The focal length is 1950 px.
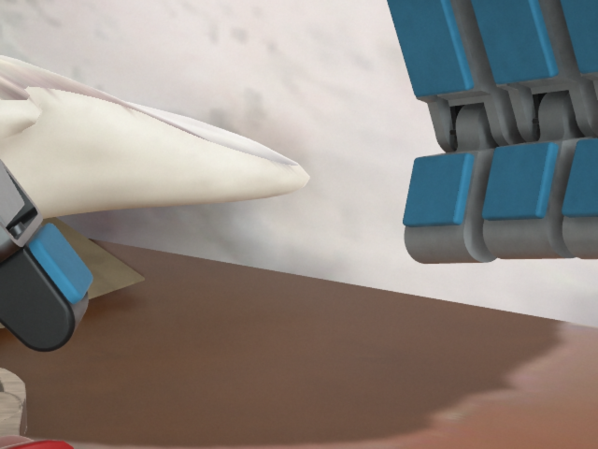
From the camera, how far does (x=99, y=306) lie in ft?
2.105

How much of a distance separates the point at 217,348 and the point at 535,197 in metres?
0.171

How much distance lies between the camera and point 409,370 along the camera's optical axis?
58.7 centimetres

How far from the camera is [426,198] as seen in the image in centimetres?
49.7

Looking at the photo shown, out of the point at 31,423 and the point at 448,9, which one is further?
the point at 31,423

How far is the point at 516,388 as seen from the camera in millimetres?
574

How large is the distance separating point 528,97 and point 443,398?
117 mm

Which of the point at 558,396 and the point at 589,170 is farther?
the point at 558,396

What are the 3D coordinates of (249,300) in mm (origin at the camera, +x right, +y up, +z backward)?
(-16, -25, -648)

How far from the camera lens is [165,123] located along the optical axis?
624 millimetres

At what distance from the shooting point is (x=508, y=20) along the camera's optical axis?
0.467 m

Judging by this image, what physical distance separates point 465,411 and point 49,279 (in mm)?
148

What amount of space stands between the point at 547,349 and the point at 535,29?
17.0 centimetres

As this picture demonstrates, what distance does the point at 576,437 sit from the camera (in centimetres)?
53.9

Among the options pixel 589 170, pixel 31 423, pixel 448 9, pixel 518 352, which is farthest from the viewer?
pixel 518 352

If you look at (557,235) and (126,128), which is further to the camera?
(126,128)

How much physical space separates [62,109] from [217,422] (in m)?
0.115

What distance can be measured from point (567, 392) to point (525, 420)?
26mm

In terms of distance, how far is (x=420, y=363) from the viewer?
59.3 centimetres

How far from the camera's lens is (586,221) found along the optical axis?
0.444 meters

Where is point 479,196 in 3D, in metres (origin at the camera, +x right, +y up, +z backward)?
(0.045, 0.007, -0.489)

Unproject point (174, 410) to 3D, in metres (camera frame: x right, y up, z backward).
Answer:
(-0.036, -0.053, -0.556)

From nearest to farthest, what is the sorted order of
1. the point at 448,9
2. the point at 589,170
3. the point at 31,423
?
the point at 589,170 → the point at 448,9 → the point at 31,423
